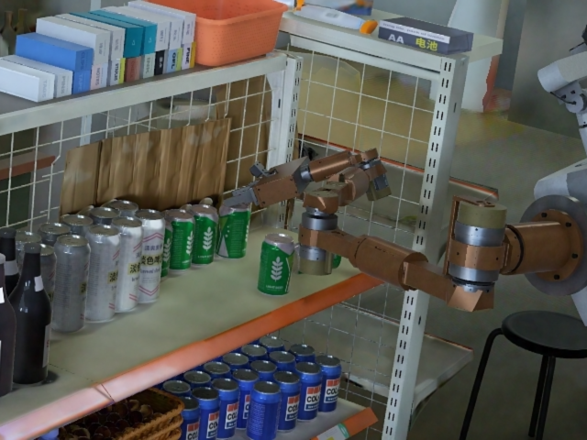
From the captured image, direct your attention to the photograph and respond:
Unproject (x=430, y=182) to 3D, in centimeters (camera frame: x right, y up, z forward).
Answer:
(27.8, 7.5, 328.6)

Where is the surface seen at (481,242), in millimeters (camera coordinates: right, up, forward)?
(287, -34, 2481)

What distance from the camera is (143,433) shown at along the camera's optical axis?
9.546ft

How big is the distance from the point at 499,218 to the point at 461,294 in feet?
0.433

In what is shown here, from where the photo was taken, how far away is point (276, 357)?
3.369 m

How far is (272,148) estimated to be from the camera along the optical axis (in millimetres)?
3426

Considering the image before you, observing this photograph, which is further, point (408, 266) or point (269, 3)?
point (269, 3)

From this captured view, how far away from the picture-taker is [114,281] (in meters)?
2.856

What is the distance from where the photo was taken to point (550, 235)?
8.483 ft

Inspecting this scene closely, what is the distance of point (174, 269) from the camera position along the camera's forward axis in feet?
10.304

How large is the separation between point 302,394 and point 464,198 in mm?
924

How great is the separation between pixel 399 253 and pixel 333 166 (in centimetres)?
53.4

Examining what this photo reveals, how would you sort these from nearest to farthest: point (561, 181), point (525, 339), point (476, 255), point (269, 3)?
point (476, 255) < point (561, 181) < point (269, 3) < point (525, 339)

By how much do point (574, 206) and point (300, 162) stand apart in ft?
2.433

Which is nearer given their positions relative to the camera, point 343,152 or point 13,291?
point 13,291

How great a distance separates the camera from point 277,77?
3.381 metres

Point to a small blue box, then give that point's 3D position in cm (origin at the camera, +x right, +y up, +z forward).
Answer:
(69, 58), at (-40.1, 29.0, 290.5)

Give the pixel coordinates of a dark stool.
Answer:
(582,340)

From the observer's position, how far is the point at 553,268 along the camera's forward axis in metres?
2.612
